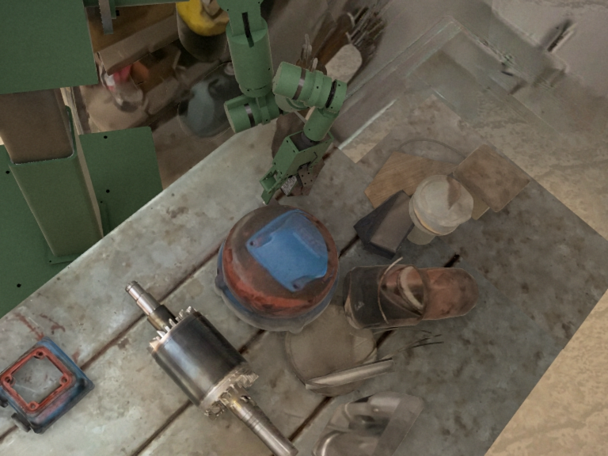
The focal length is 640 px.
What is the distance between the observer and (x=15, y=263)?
6.069ft

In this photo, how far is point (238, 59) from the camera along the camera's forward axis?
3.938ft

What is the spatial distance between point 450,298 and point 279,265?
0.360m

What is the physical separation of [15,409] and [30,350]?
10.9cm

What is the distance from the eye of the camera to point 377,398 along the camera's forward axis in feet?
4.212

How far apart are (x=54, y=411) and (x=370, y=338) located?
63.3 centimetres

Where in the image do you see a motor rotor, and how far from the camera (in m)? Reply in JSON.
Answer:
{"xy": [212, 359], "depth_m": 1.173}

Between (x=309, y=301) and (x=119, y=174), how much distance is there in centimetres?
100.3

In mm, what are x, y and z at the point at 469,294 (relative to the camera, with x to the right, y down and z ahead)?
(345, 137, 1340)

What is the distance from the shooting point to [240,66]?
3.985 ft

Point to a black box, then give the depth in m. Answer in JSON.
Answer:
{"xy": [390, 235], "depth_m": 1.406}

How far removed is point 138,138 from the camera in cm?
208.0

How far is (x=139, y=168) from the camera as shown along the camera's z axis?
6.683 feet

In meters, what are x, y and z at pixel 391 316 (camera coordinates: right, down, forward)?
(0.175, 0.176, 1.287)

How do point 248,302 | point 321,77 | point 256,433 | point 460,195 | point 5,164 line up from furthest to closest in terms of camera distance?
point 5,164 > point 460,195 > point 248,302 > point 256,433 > point 321,77

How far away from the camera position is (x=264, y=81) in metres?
1.257

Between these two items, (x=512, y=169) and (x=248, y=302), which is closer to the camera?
(x=248, y=302)

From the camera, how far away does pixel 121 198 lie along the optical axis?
1985 millimetres

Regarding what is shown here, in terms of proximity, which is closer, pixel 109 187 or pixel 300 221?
pixel 300 221
